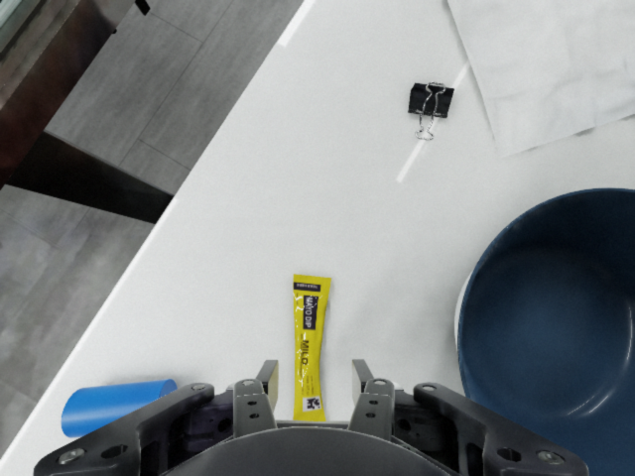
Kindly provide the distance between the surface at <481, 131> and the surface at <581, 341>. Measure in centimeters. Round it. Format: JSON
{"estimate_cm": 17}
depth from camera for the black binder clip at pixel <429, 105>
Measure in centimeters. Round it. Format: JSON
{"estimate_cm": 24}
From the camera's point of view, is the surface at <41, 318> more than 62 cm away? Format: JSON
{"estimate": true}
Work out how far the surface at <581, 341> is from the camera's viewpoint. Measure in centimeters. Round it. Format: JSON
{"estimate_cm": 22}
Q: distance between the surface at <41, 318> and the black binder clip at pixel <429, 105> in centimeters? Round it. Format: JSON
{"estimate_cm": 138}
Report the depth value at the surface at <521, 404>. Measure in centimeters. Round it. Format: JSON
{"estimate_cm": 21}
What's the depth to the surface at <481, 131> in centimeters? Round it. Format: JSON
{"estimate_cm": 24}
